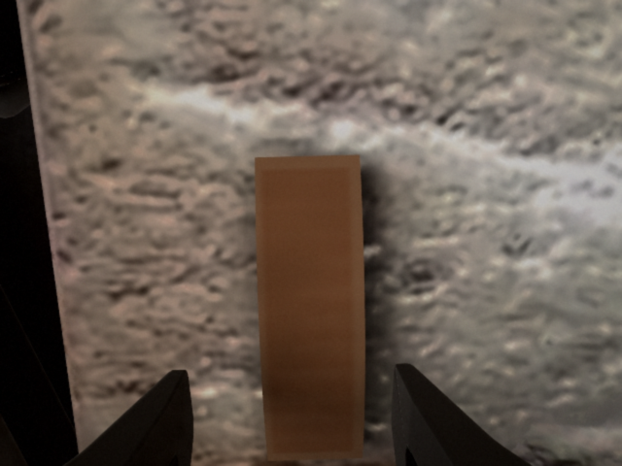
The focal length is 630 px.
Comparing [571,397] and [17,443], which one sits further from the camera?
[17,443]

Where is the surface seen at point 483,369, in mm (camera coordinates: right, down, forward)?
(39, 31, 143)

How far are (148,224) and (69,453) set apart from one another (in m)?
0.512

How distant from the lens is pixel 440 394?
0.097 m

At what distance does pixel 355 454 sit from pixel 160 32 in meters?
0.099

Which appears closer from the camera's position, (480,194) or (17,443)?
(480,194)

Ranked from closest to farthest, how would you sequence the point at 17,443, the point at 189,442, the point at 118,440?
1. the point at 118,440
2. the point at 189,442
3. the point at 17,443

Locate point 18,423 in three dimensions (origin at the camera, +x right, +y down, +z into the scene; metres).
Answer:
(-0.248, 0.162, 0.538)

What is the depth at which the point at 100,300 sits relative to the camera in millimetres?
138

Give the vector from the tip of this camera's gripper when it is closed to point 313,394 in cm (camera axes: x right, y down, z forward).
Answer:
(0.4, 0.4, 1.4)

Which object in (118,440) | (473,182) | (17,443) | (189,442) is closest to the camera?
(118,440)

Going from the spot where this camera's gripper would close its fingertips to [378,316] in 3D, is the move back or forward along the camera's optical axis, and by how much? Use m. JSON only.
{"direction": "forward", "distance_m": 0.024}

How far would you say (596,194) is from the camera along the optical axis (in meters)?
0.135

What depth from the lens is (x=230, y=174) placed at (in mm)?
133

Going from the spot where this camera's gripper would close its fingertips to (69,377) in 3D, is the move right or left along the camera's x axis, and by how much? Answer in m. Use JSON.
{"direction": "left", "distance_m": 0.051}

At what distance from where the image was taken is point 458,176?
0.439 ft

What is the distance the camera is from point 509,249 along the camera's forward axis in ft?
0.450

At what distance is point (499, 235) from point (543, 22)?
0.146ft

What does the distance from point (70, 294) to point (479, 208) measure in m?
0.090

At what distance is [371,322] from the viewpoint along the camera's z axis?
0.140 m

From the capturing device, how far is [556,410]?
0.476 ft

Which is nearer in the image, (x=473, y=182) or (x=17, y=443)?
(x=473, y=182)

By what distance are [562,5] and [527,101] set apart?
2.0cm

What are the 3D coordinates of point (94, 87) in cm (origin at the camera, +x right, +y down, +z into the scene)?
(-4.4, -3.0, 12.9)

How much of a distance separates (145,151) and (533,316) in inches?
3.60

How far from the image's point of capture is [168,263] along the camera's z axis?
0.137 m

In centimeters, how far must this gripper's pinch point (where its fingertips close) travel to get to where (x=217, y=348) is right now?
3.1
